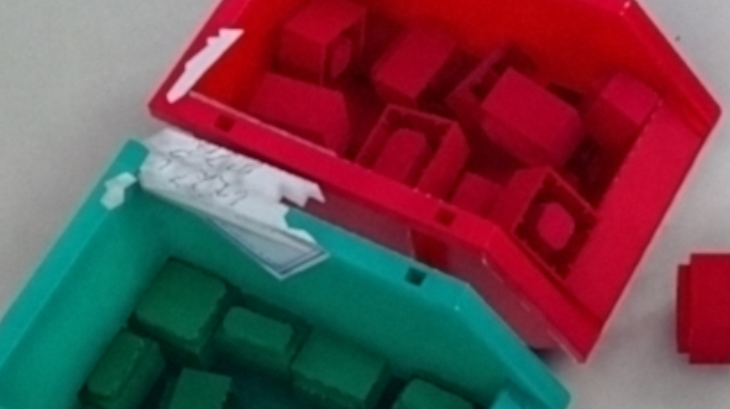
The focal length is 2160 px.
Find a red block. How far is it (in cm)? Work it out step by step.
Location: (627, 109)
Edges: (588, 88), (637, 126)
Size in the image = √((637 - 588)² + (126 - 88)²) = 62 px
Real size ≈ 2.3 cm
Distance from the camera = focal length × real size / size in the image = 2160 × 2.3 / 62 = 80.1 cm
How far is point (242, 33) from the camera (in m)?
0.800
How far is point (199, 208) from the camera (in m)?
0.758
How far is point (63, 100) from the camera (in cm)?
87.4
